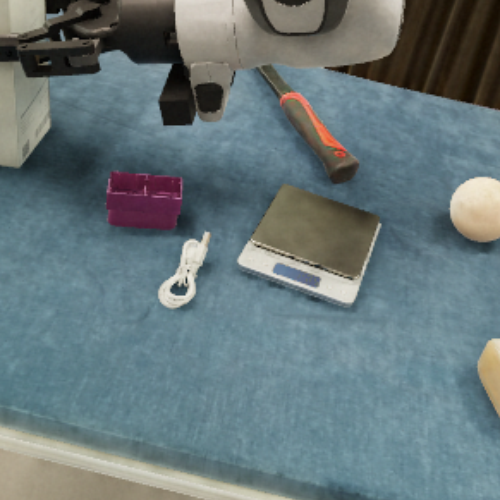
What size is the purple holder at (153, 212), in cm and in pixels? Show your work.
True size ≈ 6.2 cm
Opposite edges: (106, 198), (181, 204)
Apparent size = √((181 − 106)² + (204 − 198)²) = 75 px
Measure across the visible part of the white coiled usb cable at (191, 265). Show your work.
True size ≈ 7.0 cm
Opposite edges: (168, 307), (209, 233)
Apparent size = √((209 − 168)² + (307 − 233)²) = 85 px
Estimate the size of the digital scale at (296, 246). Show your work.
True size ≈ 10.2 cm
Opposite edges: (258, 225), (367, 263)
Apparent size = √((367 − 258)² + (263 − 225)²) = 115 px
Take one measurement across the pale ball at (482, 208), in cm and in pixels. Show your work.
True size ≈ 6.2 cm
Opposite edges: (482, 177), (482, 242)
Apparent size = 242 − 177 = 65 px
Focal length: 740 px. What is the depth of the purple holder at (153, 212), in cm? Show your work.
Distance from the camera = focal length × true size / apparent size = 740 × 6.2 / 75 = 61.2 cm
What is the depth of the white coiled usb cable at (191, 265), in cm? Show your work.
Distance from the camera = focal length × true size / apparent size = 740 × 7.0 / 85 = 60.9 cm
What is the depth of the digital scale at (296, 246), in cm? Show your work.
Distance from the camera = focal length × true size / apparent size = 740 × 10.2 / 115 = 65.6 cm
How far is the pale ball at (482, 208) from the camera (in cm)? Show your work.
Distance from the camera = focal length × true size / apparent size = 740 × 6.2 / 65 = 70.6 cm
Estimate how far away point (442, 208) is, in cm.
76.8
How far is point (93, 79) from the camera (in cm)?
83.4
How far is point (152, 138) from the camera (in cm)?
76.3
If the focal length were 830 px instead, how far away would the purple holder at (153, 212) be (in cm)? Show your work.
Distance from the camera = focal length × true size / apparent size = 830 × 6.2 / 75 = 68.6 cm
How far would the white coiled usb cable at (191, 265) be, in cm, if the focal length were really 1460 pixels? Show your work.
Distance from the camera = focal length × true size / apparent size = 1460 × 7.0 / 85 = 120.2 cm
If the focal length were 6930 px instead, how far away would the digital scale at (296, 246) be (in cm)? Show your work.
Distance from the camera = focal length × true size / apparent size = 6930 × 10.2 / 115 = 614.7 cm
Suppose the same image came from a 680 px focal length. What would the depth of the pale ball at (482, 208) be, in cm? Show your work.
Distance from the camera = focal length × true size / apparent size = 680 × 6.2 / 65 = 64.9 cm
